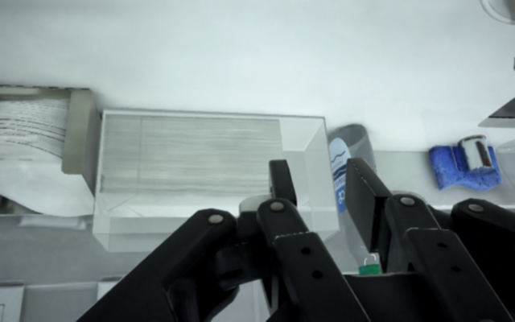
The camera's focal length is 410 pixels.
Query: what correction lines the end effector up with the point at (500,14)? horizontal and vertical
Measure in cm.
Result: right: 10.4 cm, up: 6.3 cm
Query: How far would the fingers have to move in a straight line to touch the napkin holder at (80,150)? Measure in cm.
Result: around 36.4 cm
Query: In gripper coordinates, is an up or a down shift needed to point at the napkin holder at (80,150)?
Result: down
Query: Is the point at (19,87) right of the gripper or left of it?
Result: left
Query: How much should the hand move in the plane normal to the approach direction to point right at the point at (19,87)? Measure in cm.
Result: left: 28.0 cm, down: 2.7 cm
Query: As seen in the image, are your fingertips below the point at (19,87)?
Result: yes
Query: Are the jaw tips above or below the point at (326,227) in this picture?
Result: above
